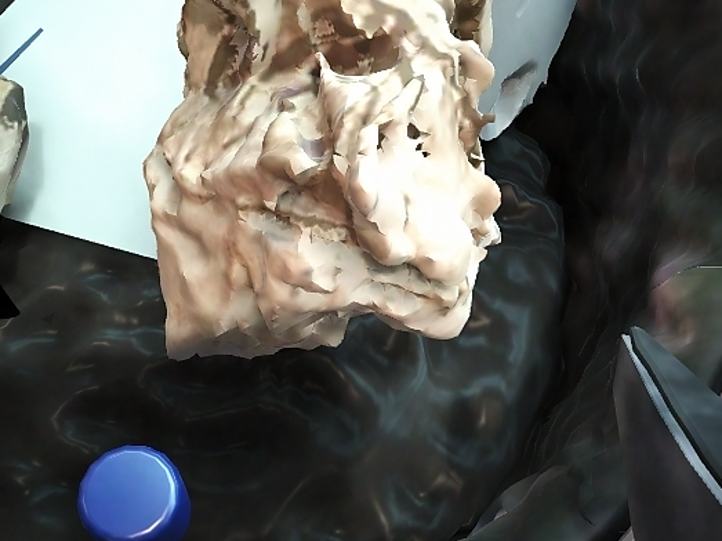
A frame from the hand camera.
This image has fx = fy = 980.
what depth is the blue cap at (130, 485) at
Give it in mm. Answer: Approximately 165 mm.
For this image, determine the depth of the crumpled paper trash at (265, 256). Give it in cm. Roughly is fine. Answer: Approximately 14 cm.
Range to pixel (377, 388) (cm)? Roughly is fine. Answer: Approximately 20 cm.
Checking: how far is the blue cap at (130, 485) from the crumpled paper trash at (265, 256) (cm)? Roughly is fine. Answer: Approximately 5 cm.
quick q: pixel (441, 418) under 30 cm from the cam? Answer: Yes.
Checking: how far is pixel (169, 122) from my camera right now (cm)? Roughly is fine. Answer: Approximately 16 cm.
